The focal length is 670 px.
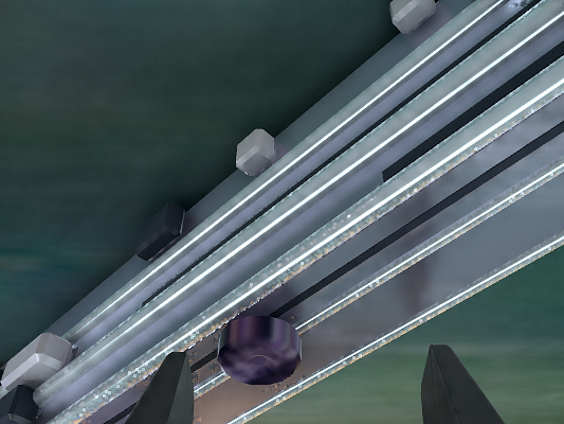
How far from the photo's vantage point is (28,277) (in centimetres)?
18.6

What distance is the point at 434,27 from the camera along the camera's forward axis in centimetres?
12.3

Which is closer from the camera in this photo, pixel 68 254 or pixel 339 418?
pixel 68 254

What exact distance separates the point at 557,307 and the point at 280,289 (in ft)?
0.360

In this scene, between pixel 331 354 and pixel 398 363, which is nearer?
pixel 331 354

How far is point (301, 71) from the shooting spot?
0.141 m

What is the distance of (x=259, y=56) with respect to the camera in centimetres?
13.9

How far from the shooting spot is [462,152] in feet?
0.317

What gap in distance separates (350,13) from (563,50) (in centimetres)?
5.0

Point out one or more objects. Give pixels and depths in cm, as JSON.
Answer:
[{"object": "dark round bumper", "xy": [276, 352], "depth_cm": 11.7}]

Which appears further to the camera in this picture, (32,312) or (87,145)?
(32,312)

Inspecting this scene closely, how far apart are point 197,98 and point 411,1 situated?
5.0cm

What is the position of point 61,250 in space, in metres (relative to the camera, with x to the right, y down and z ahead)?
(-0.058, 0.010, 0.179)

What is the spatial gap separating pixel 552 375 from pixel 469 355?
1.22 inches

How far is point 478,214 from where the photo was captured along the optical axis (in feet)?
0.342

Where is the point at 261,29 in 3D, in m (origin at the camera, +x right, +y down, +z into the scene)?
(-0.004, -0.037, 0.135)

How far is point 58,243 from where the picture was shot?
0.580 ft

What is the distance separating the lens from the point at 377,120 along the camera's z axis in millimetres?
120
